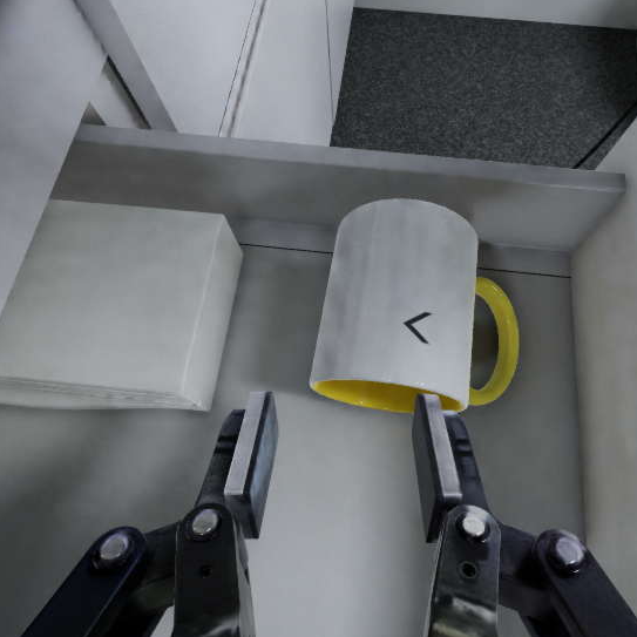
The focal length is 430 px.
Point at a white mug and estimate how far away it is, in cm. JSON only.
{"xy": [399, 270], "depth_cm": 20.1}
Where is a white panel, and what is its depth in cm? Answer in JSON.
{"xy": [339, 25], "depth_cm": 97.1}
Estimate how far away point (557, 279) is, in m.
0.290
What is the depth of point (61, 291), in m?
0.234
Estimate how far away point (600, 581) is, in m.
0.086
